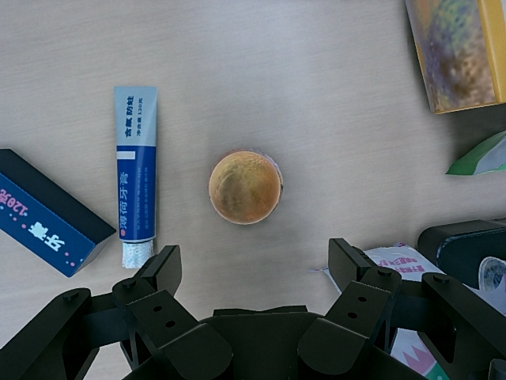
Do I correct left or right to get aligned with the golden-brown dome near <239, 180>?
=> left
What distance is the surface at <316, 260> from the robot's fingertips? Don't use digits.
=> one hundred sixty-seven millimetres
Along the approach axis only, how far from the fingertips to the dark blue toothpaste box near <50, 207>? Don't use digits.
=> one hundred one millimetres
fingertips to the surface at <130, 187> under 300 millimetres? Reply YES or NO.
=> YES
how far r the fingers from the surface at <463, 142>
Don't use digits.
=> two hundred sixty-six millimetres
What is the projected distance from the fingertips to the golden-brown dome near <239, 180> along the approach direction? Don't use digits.
=> seventy-seven millimetres
